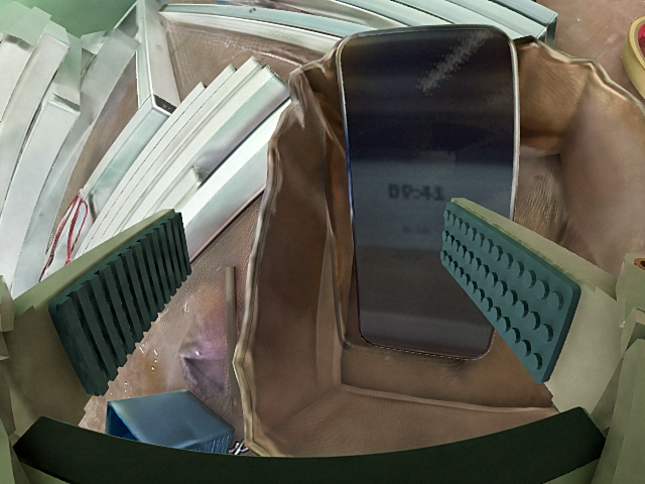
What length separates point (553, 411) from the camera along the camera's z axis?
5.13 inches

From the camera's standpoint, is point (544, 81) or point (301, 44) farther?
point (301, 44)

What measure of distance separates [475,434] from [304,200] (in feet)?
0.477

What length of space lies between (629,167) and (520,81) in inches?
2.51

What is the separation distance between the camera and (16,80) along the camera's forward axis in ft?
0.859

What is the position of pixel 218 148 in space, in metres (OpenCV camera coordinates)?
(-0.095, -0.085, 0.281)

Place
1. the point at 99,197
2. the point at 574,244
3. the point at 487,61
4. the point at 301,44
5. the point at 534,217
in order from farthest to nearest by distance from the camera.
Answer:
the point at 99,197
the point at 301,44
the point at 534,217
the point at 574,244
the point at 487,61

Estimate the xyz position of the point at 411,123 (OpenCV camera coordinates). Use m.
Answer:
(0.038, -0.050, 0.129)

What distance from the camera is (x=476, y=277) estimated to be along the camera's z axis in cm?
7.1

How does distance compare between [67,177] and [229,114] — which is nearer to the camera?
[229,114]

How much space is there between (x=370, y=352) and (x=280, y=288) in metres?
0.094

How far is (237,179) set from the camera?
25.0 centimetres

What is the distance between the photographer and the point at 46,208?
407 mm

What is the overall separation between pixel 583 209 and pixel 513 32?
124 millimetres

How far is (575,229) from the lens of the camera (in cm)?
15.5

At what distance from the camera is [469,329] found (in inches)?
6.17

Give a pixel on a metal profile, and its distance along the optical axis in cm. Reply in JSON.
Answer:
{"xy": [328, 34], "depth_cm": 23.2}

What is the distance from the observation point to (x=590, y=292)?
0.117ft
